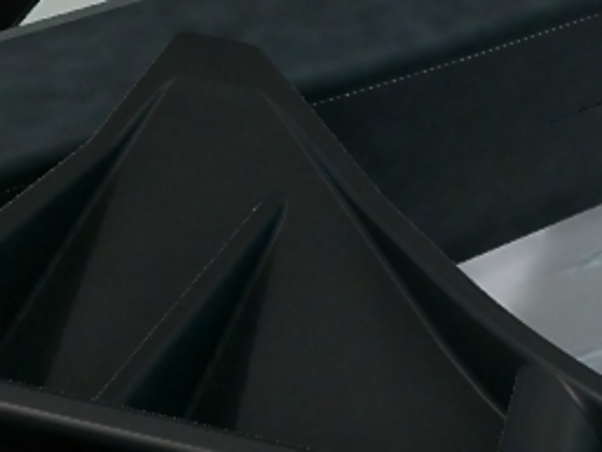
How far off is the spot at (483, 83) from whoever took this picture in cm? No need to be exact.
The spot at (483, 83) sits about 20 centimetres away.

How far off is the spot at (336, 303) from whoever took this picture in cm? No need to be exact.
The spot at (336, 303) sits about 16 centimetres away.

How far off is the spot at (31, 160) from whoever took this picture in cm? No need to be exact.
The spot at (31, 160) sits about 18 centimetres away.

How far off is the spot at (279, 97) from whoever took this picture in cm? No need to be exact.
The spot at (279, 97) sits about 18 centimetres away.

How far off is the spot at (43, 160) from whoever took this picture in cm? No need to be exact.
The spot at (43, 160) sits about 18 centimetres away.

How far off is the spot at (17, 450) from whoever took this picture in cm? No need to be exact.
The spot at (17, 450) sits about 13 centimetres away.

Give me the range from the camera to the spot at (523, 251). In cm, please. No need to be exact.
It's about 38 centimetres away.

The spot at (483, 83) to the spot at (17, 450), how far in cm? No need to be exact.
My estimate is 10 centimetres.

